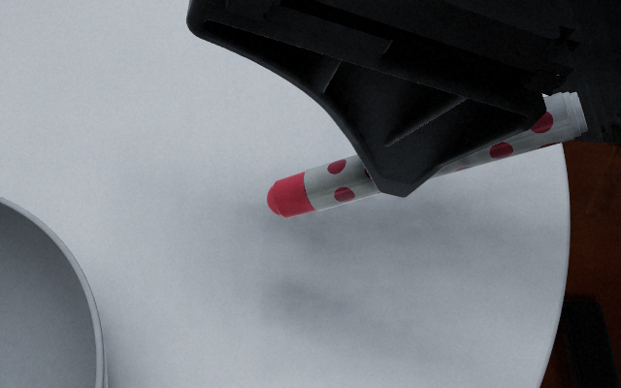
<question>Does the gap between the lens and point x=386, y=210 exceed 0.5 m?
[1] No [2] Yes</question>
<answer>[1] No</answer>
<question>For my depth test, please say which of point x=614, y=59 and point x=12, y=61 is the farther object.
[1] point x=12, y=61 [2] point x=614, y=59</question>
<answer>[2] point x=614, y=59</answer>
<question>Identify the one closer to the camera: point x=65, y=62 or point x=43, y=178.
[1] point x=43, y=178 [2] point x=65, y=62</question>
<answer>[1] point x=43, y=178</answer>
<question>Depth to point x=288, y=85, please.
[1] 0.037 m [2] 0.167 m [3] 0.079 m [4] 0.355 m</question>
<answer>[4] 0.355 m</answer>
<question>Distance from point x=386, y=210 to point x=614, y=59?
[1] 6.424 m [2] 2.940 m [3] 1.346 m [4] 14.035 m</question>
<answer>[3] 1.346 m</answer>
